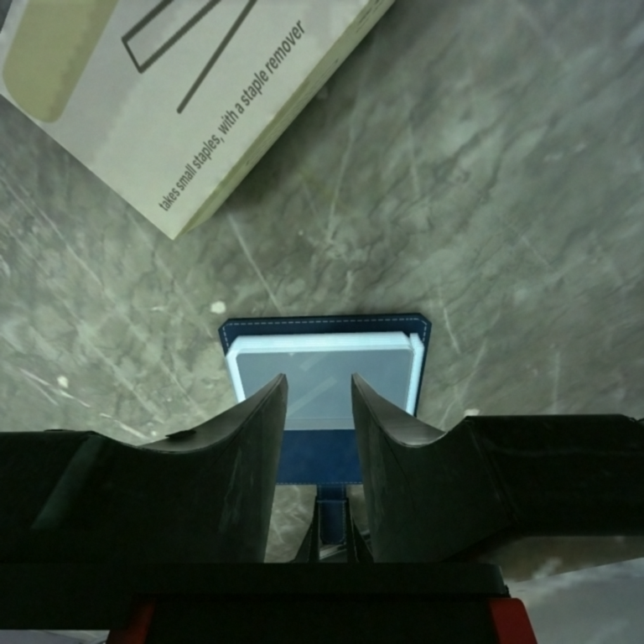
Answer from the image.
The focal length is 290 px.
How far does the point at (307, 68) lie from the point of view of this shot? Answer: About 7.1 cm.
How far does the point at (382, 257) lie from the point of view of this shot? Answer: About 13.1 cm.
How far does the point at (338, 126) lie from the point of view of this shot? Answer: About 10.6 cm.
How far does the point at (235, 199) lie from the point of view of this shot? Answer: About 11.9 cm.
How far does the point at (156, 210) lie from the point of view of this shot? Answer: About 8.9 cm.
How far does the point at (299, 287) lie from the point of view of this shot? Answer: About 13.9 cm.
